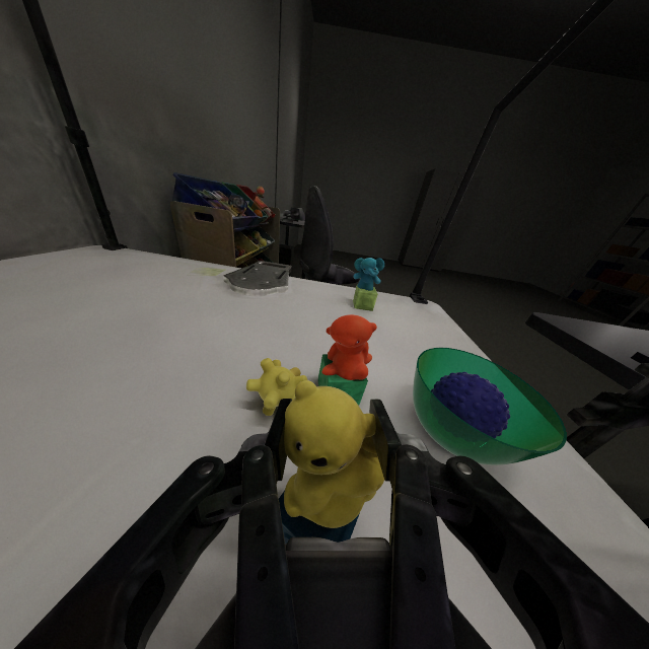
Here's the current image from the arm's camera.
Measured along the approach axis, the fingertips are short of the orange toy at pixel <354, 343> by 10.8 cm.
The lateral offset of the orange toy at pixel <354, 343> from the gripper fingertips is 3.1 cm right.
